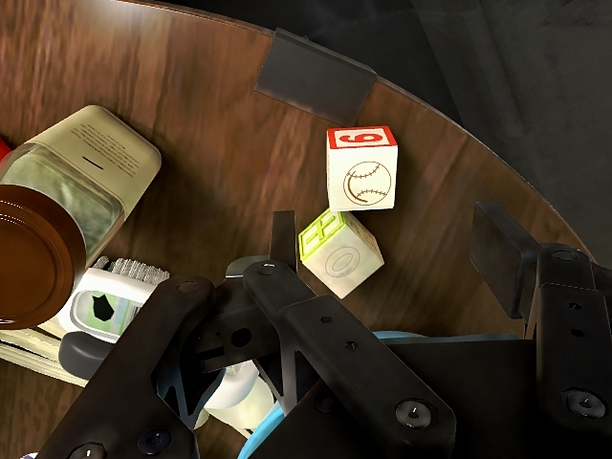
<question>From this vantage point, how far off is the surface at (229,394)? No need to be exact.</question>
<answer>I'd say 23 cm.</answer>
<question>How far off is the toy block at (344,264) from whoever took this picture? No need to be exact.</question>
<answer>Estimated at 24 cm.</answer>
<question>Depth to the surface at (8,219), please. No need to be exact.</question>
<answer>The depth is 14 cm.</answer>
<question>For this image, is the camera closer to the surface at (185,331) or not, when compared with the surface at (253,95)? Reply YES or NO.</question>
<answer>YES</answer>
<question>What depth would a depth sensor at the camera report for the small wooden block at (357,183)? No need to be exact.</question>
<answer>The depth is 22 cm.</answer>
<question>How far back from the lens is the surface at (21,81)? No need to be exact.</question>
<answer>Somewhere near 23 cm.</answer>
